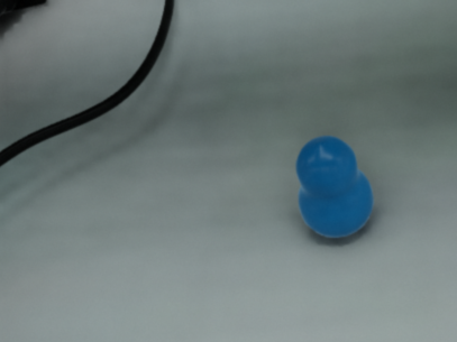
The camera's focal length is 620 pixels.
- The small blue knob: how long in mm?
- 33 mm
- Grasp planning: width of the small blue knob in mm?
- 23 mm
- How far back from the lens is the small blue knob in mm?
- 184 mm
